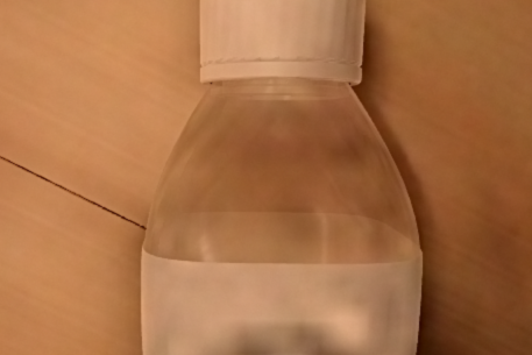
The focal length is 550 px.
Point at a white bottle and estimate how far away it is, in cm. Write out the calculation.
Position in the image: (304, 182)
Edge pixels: (142, 331), (417, 331)
Apparent size = 417 − 142 = 275 px
True size ≈ 5.3 cm
Depth = focal length × true size ÷ apparent size = 550 × 5.3 ÷ 275 = 10.6 cm
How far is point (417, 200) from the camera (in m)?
0.153
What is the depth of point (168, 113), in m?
0.148
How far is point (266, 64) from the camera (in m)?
0.102
